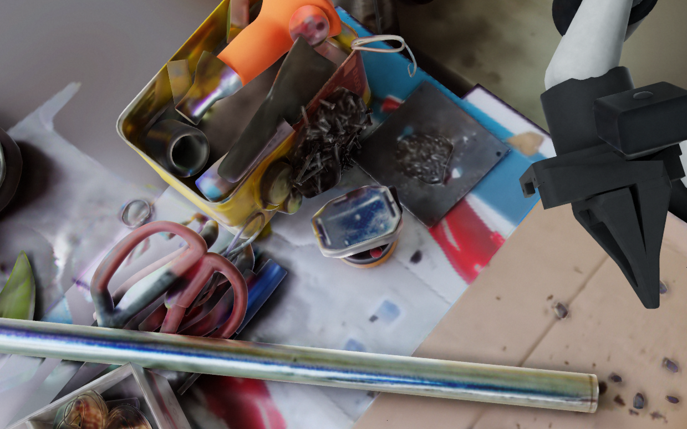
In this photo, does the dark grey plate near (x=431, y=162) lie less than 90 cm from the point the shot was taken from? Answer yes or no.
yes
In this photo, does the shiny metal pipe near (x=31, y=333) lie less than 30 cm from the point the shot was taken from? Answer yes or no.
no
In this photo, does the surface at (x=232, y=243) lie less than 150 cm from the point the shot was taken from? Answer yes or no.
yes
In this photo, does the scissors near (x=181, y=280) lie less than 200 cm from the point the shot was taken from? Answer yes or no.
yes
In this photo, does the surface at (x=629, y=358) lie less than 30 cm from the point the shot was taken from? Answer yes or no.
no
